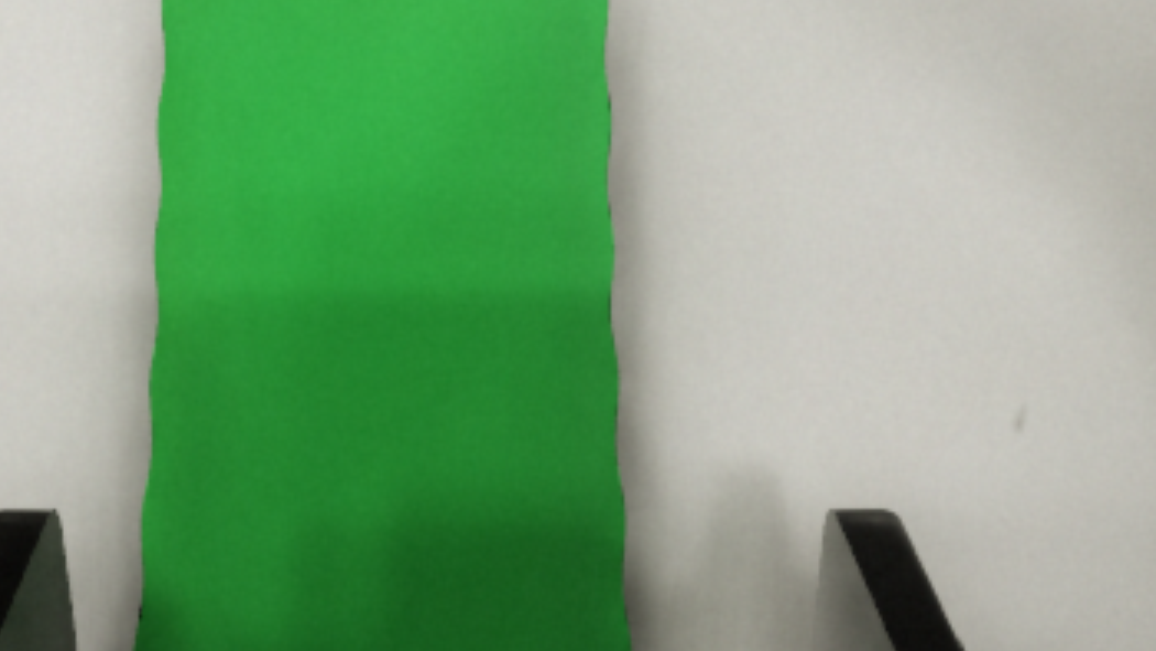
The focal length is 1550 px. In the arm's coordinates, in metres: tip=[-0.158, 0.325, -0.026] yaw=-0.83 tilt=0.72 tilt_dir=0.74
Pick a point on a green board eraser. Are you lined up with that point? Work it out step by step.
Green board eraser: pixel (358, 259)
Spot straight below the gripper: (440, 527)
Gap right in the picture ≈ -0.010 m
Gap up in the picture ≈ 0.029 m
Picture right, in the arm's axes = (cos(yaw), sin(yaw)) = (cos(-0.83), sin(-0.83)) = (0.675, -0.738)
Picture up, in the arm's axes = (-sin(yaw), cos(yaw)) = (0.738, 0.675)
Move = gap right × picture right + gap up × picture up = -0.010 × (0.675, -0.738) + 0.029 × (0.738, 0.675) = (0.015, 0.027) m
New position = tip + move = (-0.158, 0.325) + (0.015, 0.027) = (-0.143, 0.352) m
Distance to move = √(0.015² + 0.027²) = 0.031 m
Lined up (within 0.02 m)? 0.031 ≥ 0.02, so no
